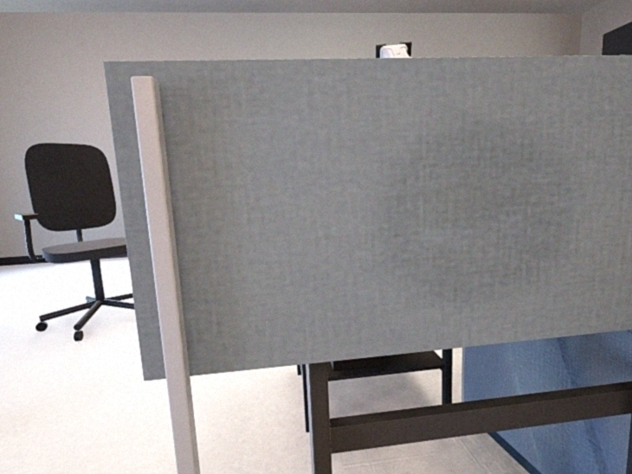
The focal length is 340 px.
How far from the camera would you say the spot at pixel x=545, y=191 is, in cm? Leave out the unit. 40.3
I want to know how far the spot at pixel x=471, y=352 is from the camera. (in cm) Leave out the unit. 110.7
Estimate the distance from the camera to the spot at pixel x=483, y=394. (in cm) Leave out the unit. 107.0
